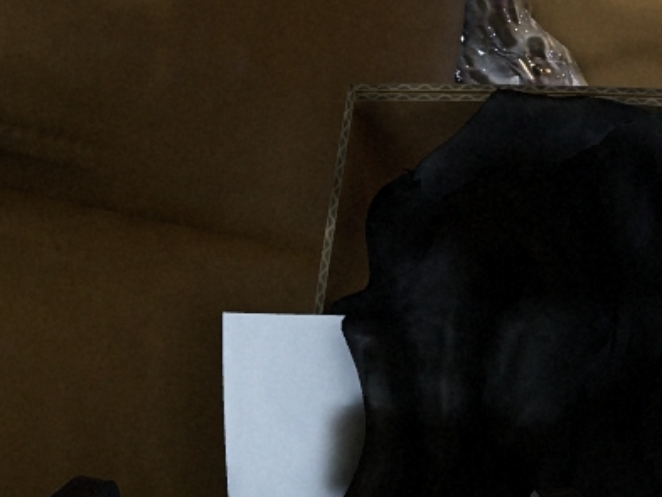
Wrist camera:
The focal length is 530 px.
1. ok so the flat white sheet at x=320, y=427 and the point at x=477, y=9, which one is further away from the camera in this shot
the point at x=477, y=9
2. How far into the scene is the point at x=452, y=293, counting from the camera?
~14.7 centimeters
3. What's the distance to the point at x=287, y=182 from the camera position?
~21.1 centimeters
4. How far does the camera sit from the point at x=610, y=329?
~13.2 centimeters
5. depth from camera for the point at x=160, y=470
~15.4 centimeters
